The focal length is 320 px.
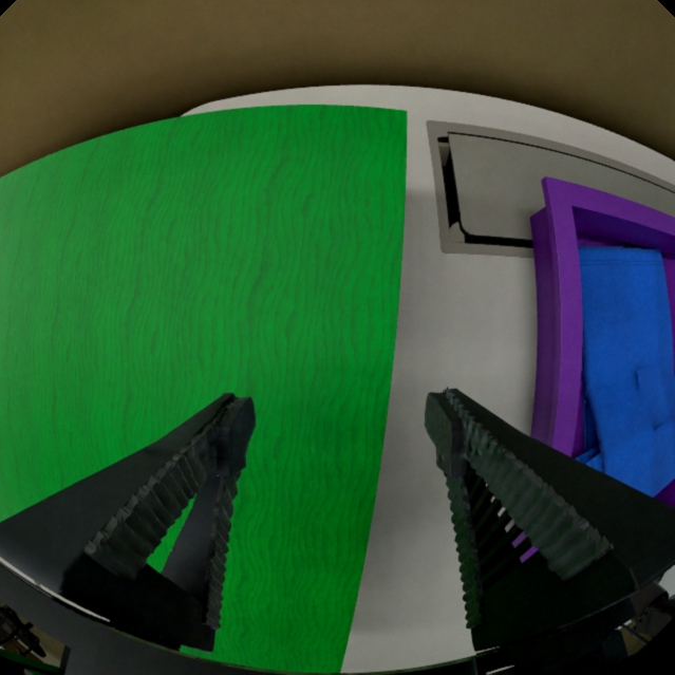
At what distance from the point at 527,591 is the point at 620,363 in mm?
309

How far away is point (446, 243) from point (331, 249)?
5.48 inches

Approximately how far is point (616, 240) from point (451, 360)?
23.5 cm

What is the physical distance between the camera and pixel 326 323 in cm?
15.8

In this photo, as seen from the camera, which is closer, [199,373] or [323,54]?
[199,373]

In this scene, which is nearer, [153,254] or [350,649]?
[153,254]

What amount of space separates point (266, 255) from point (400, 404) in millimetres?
164

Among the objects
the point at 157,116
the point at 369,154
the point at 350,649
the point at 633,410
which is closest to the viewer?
the point at 369,154

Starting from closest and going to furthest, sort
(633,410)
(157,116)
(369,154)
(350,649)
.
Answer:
(369,154) → (633,410) → (350,649) → (157,116)

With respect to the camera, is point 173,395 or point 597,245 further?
point 597,245

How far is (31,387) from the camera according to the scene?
17.0 cm

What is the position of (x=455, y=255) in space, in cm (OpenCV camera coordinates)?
(10.0, -7.0, 25.4)

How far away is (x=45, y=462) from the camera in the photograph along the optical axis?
0.170m

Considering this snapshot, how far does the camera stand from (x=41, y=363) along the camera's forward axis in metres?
0.169

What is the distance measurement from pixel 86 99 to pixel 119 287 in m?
0.308

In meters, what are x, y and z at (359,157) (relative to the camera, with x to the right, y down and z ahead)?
(0.012, -0.098, 0.156)

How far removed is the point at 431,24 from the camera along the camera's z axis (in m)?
0.185

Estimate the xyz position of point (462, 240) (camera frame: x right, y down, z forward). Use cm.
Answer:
(10.7, -8.3, 25.2)

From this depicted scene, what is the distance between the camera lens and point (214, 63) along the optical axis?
0.231 meters

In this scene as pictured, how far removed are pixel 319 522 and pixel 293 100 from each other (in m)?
0.358

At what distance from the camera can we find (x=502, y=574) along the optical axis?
0.062 m

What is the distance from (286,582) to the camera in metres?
0.160

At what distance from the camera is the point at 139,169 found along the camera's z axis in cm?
16.4
